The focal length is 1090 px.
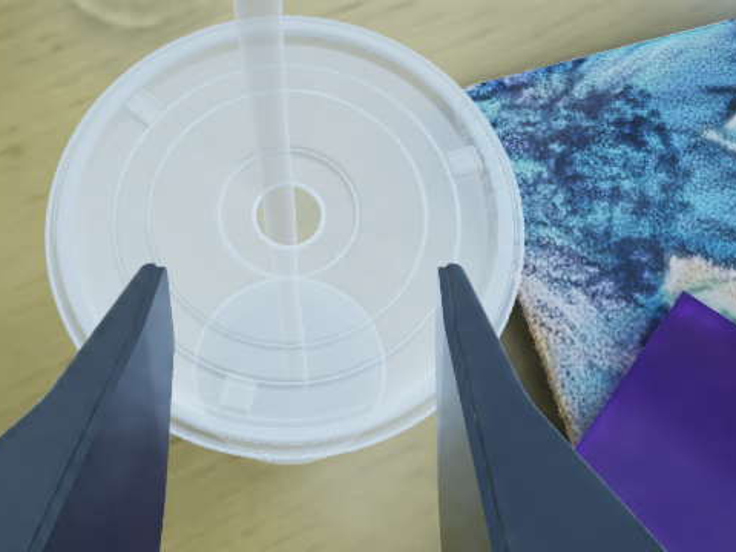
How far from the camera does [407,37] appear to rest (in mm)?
381

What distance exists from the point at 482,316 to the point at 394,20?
279 millimetres

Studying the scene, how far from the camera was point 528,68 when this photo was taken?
0.380 m

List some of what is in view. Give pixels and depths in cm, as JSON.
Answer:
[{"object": "long thin white strip", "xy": [270, 69], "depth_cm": 16.5}]

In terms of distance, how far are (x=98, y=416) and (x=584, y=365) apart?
24.4 cm

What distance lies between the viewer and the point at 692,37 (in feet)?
1.219

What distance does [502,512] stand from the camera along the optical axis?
9.3 cm

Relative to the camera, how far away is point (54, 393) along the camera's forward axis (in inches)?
4.25

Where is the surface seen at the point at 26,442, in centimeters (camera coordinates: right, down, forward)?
(-3.1, 1.5, 10.1)

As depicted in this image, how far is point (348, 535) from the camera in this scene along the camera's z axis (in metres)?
0.323

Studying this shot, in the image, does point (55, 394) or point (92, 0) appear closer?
point (55, 394)

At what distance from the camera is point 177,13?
0.378 metres

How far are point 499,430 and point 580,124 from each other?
0.881ft

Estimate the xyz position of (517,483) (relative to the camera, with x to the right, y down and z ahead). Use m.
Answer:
(0.013, 0.018, 0.096)

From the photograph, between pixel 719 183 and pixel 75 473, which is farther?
pixel 719 183

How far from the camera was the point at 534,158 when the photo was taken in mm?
353

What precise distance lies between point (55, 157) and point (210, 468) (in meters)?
0.115

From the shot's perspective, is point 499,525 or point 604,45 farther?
point 604,45
